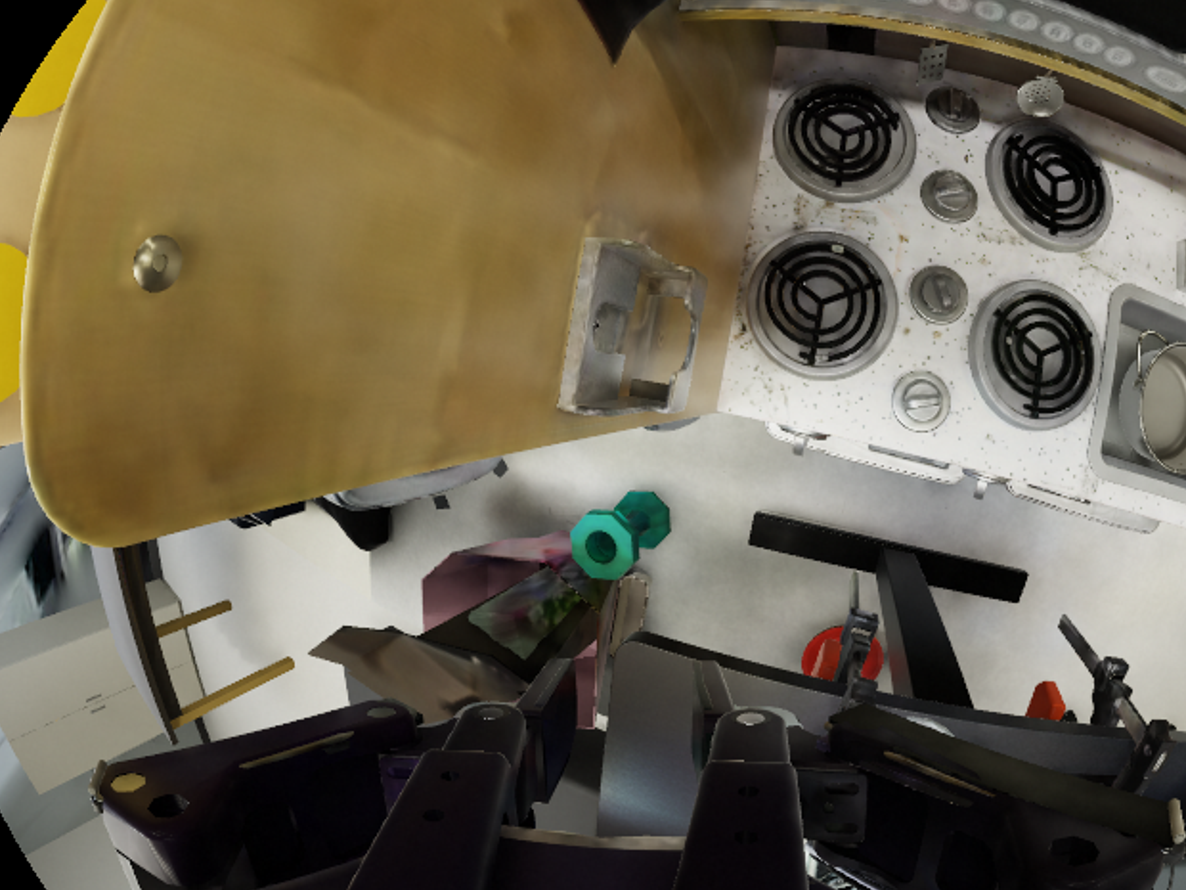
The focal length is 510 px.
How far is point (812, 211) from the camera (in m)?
0.407
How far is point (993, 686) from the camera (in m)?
0.927
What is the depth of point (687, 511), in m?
1.097
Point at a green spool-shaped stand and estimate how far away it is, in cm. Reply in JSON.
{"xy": [605, 544], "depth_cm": 99.5}
